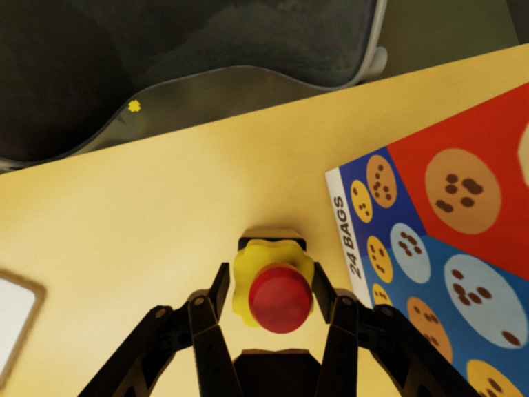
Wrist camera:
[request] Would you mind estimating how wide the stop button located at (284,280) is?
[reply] 5.9cm
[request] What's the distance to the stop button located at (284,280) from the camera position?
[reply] 9.2cm
